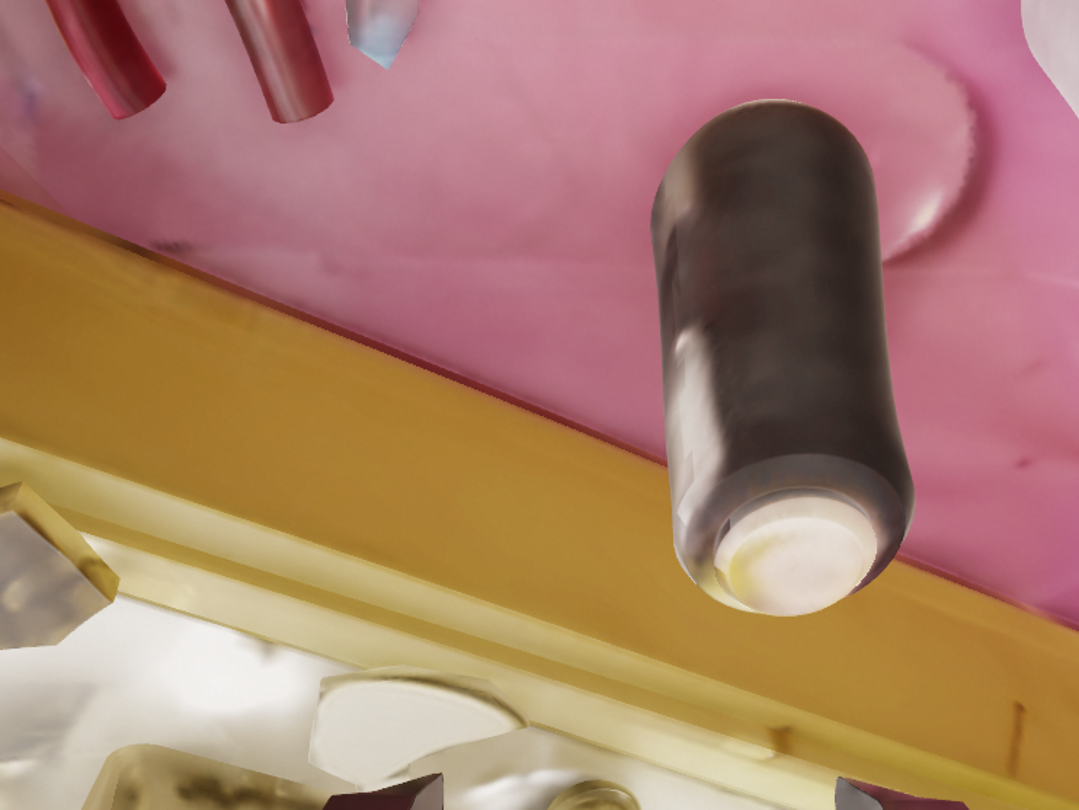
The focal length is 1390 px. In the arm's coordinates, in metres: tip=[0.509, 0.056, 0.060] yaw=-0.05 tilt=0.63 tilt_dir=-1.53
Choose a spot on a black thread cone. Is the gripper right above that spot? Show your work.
Black thread cone: at (758, 300)
Where the gripper would land: (593, 323)
Gap right in the image ~ 0.028 m
Gap up in the image ~ 0.047 m
Image right, in the arm's axes = (cos(yaw), sin(yaw)) = (cos(-0.05), sin(-0.05)) = (0.999, -0.050)
Image up, in the arm's axes = (-sin(yaw), cos(yaw)) = (0.050, 0.999)
Move = gap right * image right + gap up * image up = 0.028 * (0.999, -0.050) + 0.047 * (0.050, 0.999) = (0.030, 0.046) m
Goal = tip + move = (0.509, 0.056) + (0.030, 0.046) = (0.539, 0.102) m
Distance to move = sqrt(0.030**2 + 0.046**2) = 0.055 m
Lined up (within 0.02 m)? 0.055 >= 0.02, so no
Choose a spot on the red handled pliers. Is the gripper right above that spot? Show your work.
Red handled pliers: at (279, 53)
Where the gripper would land: (593, 323)
Gap right in the image ~ -0.063 m
Gap up in the image ~ 0.075 m
Image right, in the arm's axes = (cos(yaw), sin(yaw)) = (cos(-0.05), sin(-0.05)) = (0.999, -0.050)
Image up, in the arm's axes = (-sin(yaw), cos(yaw)) = (0.050, 0.999)
Move = gap right * image right + gap up * image up = -0.063 * (0.999, -0.050) + 0.075 * (0.050, 0.999) = (-0.059, 0.078) m
Goal = tip + move = (0.509, 0.056) + (-0.059, 0.078) = (0.450, 0.134) m
Distance to move = sqrt((-0.059)**2 + 0.078**2) = 0.098 m
Lined up (within 0.02 m)? 0.098 >= 0.02, so no
